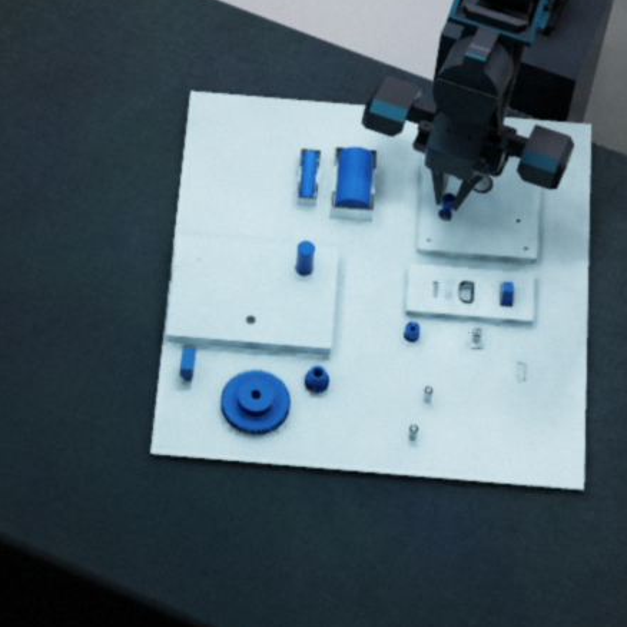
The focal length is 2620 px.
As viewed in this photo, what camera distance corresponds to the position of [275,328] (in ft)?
7.76

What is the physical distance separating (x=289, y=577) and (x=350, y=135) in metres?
0.45

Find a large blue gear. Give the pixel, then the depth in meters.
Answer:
(249, 392), 2.325 meters

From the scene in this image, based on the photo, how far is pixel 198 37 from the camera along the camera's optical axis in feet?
8.32

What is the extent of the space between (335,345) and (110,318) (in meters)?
0.21

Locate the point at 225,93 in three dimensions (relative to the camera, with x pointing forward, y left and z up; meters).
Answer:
(2.506, 0.084, 0.211)

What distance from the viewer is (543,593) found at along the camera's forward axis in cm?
227.6

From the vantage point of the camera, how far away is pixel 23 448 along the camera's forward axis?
91.28 inches

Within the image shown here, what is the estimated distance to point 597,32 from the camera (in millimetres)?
2580

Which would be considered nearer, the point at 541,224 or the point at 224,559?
the point at 224,559

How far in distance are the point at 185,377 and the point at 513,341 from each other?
0.30 meters

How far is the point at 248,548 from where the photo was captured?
2.28 meters

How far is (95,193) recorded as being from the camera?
244.7cm

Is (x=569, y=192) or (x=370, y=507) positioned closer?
(x=370, y=507)

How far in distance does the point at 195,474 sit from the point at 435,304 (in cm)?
27.4

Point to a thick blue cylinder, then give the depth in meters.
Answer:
[348, 192], 2.416 meters

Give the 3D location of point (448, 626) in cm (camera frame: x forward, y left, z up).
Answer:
(225.8, -11.6, -26.9)

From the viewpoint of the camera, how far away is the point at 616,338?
239.9 centimetres
